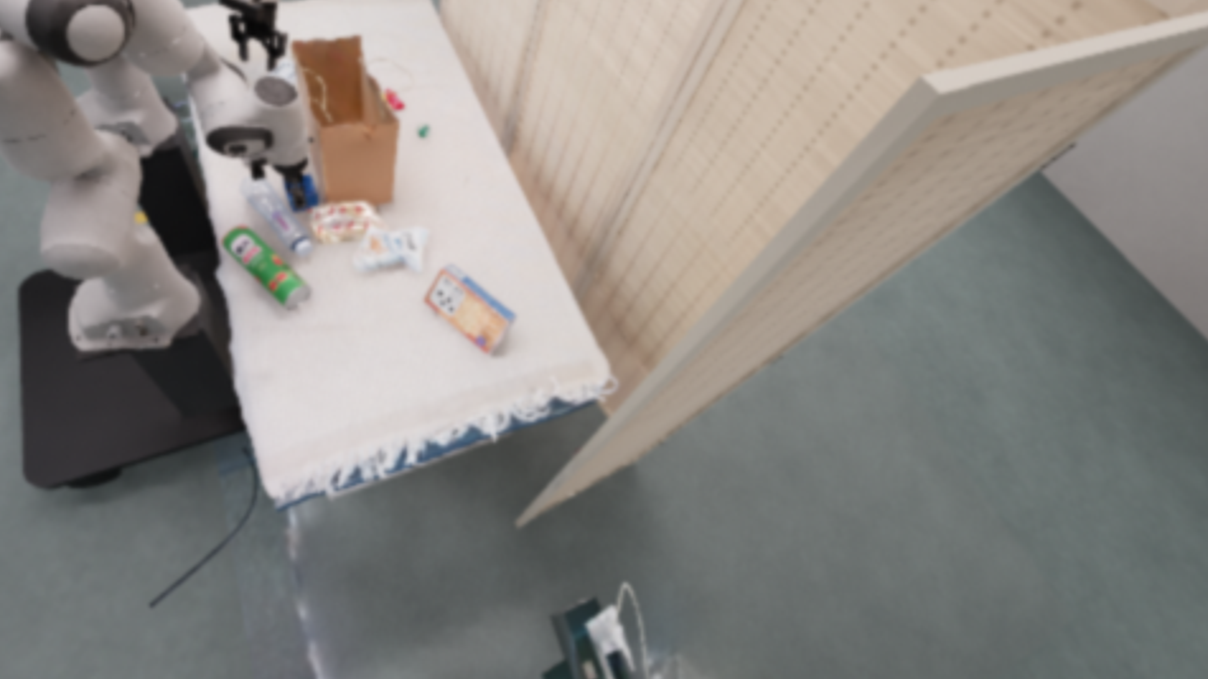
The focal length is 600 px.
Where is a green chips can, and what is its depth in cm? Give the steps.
Location: (283, 286)
Opposite edges: (231, 231), (302, 302)
Size in pixels = √((302 - 231)² + (302 - 231)²) = 100 px
Actual size ≈ 21.0 cm
Distance from the camera = focal length · actual size / size in pixels = 600 · 21.0 / 100 = 126.0 cm
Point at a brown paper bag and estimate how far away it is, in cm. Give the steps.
Location: (352, 133)
Opposite edges: (335, 38), (365, 200)
Size in pixels = √((365 - 335)² + (200 - 38)²) = 165 px
Actual size ≈ 36.7 cm
Distance from the camera = focal length · actual size / size in pixels = 600 · 36.7 / 165 = 133.5 cm
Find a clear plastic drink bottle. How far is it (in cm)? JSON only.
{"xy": [291, 230], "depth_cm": 130.1}
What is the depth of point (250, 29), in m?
1.40
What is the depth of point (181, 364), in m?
1.30
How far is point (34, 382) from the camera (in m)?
1.62
